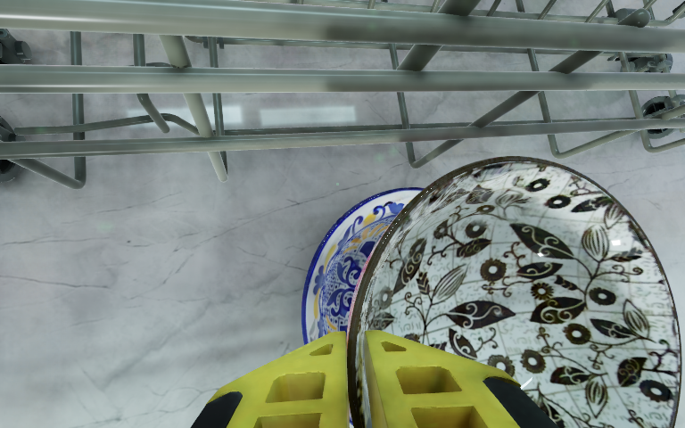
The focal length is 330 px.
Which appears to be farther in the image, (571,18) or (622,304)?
(571,18)

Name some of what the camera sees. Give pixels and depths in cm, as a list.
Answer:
- wire dish rack [294,20]: 5.9 cm

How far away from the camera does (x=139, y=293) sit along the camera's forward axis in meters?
0.184

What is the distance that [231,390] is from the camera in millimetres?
65

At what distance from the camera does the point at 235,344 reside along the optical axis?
0.191 meters

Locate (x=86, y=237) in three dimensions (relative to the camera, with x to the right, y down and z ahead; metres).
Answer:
(-0.141, 0.013, 0.183)

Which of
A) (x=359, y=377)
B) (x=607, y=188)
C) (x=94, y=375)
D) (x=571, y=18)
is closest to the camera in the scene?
(x=359, y=377)

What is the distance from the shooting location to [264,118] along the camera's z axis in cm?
22.0

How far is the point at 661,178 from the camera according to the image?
0.297 meters

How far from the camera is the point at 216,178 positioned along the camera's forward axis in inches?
8.08

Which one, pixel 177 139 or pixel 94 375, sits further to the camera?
pixel 94 375

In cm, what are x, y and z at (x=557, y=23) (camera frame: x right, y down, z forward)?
(4.8, -4.3, 7.5)

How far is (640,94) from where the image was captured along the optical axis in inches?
12.24

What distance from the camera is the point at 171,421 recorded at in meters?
0.177

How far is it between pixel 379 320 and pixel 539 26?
103 millimetres

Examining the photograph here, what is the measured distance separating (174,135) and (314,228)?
104mm

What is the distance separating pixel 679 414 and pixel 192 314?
1.195ft

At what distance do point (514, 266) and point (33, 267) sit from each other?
240 millimetres
